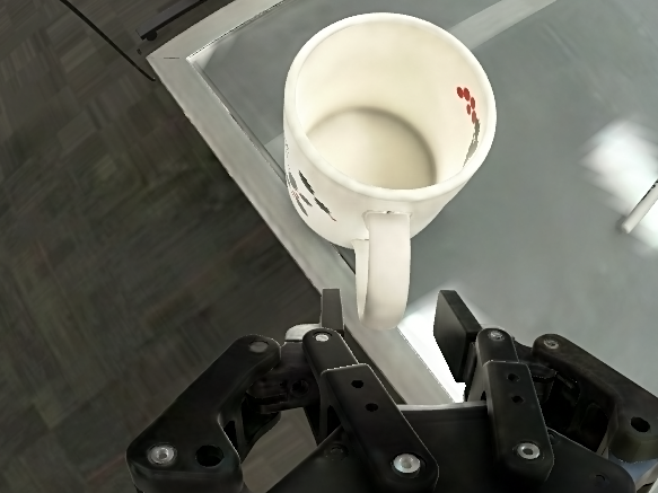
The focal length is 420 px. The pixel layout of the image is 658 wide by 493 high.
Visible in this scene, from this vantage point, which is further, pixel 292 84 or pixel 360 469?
pixel 292 84

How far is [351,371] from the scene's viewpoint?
0.097 metres

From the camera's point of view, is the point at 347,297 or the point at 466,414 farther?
the point at 347,297

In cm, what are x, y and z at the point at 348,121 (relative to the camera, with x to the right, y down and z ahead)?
(1.2, -8.1, 25.9)

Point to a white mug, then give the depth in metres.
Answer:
[401,146], 0.258 metres

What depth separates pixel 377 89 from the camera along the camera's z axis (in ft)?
0.768

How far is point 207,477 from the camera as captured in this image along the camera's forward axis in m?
0.068

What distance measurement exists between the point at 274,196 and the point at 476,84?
0.141 meters

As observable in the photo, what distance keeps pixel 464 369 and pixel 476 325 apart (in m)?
0.016

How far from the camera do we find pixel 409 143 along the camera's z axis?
258 millimetres

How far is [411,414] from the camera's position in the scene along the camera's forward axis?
0.091 m

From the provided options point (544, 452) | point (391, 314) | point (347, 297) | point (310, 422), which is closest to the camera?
point (544, 452)

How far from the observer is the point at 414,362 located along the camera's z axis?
0.245 m

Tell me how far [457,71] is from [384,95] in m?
0.070

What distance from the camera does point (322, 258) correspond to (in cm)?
25.3

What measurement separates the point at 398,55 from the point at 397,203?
0.295 ft

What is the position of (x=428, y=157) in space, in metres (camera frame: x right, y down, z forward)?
(0.064, -0.057, 0.257)

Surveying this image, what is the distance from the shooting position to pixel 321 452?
0.261 ft
